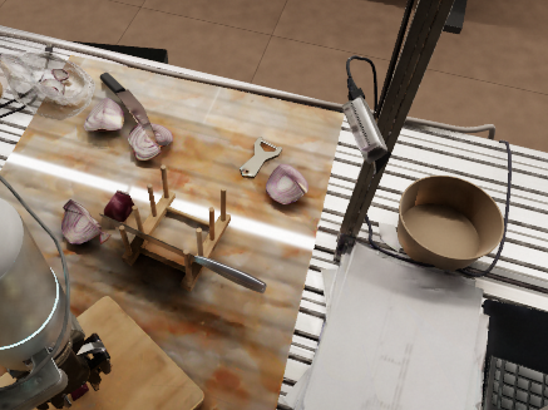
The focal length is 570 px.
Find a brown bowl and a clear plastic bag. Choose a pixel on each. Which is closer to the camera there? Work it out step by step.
Brown bowl: pixel (452, 231), depth ≈ 99.3 cm
Clear plastic bag: pixel (30, 89), depth ≈ 112.3 cm
Compare the depths: 99.3 < 112.3
Answer: brown bowl
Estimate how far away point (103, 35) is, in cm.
243.2
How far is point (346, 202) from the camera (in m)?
1.04
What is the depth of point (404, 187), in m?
1.05
